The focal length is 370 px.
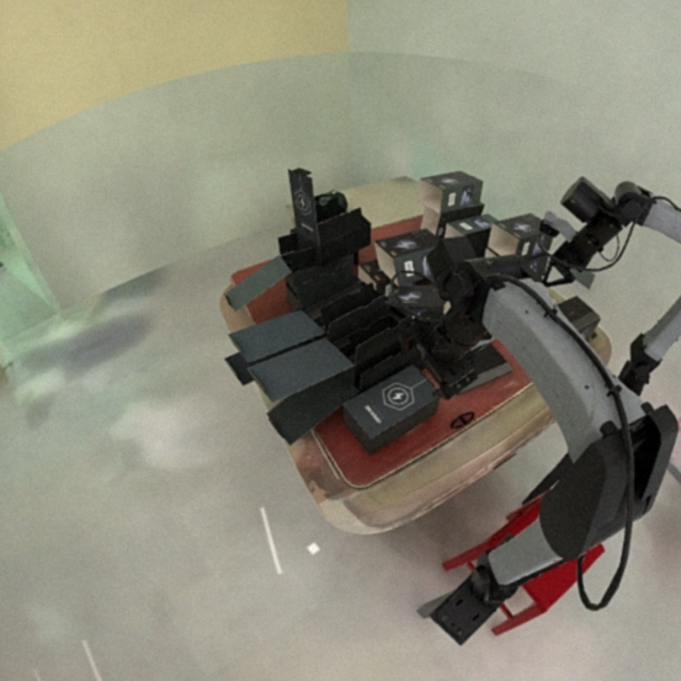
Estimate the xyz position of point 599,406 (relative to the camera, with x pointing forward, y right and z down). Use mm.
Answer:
(220, 186, 49)

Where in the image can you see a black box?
(270, 339)

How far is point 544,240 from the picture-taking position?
92.4 centimetres

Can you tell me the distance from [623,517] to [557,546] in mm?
62

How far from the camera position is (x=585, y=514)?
0.207 m

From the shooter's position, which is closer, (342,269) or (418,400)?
(418,400)

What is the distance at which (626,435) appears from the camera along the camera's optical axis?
0.191 m

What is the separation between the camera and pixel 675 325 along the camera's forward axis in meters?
0.558

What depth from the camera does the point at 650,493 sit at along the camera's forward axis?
8.32 inches

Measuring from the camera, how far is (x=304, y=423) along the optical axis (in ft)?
2.371

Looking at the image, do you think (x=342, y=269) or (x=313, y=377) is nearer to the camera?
(x=313, y=377)

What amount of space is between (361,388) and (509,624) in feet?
3.207

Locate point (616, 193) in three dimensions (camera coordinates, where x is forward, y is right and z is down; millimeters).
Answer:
(518, 508, -272)

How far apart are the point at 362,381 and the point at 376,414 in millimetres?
70

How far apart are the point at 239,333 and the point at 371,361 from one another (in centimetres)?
26.9

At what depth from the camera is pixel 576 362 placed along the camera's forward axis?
253 mm

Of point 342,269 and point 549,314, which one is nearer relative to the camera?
point 549,314

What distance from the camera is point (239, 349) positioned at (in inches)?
26.84
